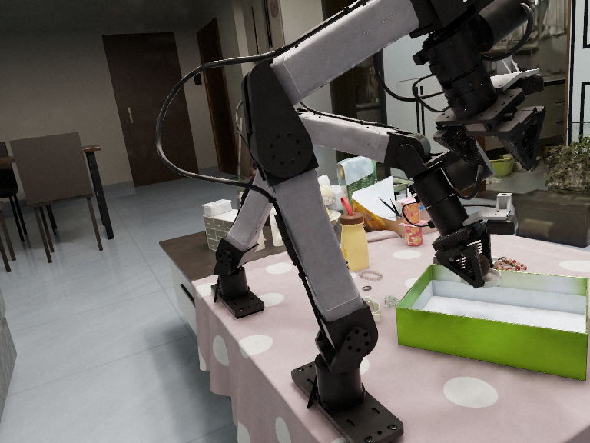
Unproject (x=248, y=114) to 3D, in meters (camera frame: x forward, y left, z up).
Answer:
(0.547, 0.058, 0.133)

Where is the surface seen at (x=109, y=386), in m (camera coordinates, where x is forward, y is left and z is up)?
(1.520, 0.645, -0.573)

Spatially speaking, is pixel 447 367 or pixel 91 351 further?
pixel 91 351

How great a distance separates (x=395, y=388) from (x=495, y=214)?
12.37 inches

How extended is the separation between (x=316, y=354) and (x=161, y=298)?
1.643 meters

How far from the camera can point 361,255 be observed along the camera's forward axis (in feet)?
3.631

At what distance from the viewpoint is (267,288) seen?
1082mm

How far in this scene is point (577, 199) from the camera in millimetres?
2268

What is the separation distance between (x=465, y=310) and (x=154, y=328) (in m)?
1.462

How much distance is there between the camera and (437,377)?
0.666 meters

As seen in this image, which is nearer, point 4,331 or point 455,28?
point 455,28

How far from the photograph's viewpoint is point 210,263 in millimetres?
1331

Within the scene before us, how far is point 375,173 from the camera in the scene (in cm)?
159.8

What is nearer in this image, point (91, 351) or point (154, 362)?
point (154, 362)

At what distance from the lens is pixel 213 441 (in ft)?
3.941

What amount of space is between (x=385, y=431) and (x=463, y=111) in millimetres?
420

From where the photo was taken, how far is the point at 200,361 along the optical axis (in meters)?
1.125
